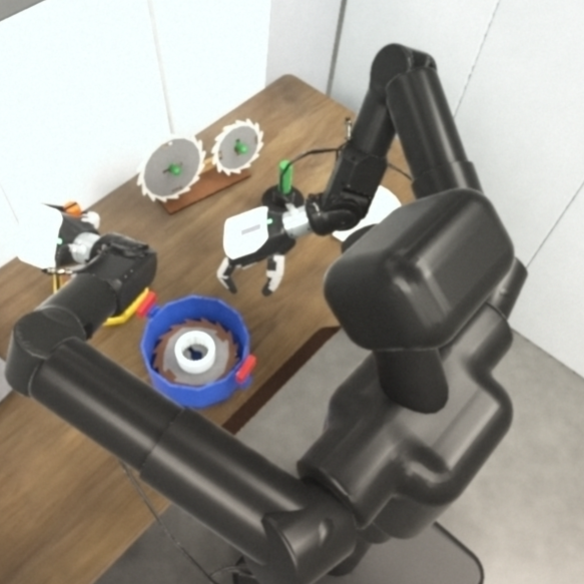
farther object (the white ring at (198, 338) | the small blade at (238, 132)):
the small blade
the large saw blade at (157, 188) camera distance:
1.2 meters
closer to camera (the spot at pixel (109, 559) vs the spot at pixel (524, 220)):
the spot at pixel (109, 559)
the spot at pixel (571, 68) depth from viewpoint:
1.4 meters
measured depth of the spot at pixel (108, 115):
1.2 meters
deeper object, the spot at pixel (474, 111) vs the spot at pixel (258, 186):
the spot at pixel (474, 111)
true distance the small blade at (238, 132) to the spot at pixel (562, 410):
1.4 meters
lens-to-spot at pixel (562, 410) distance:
2.0 meters
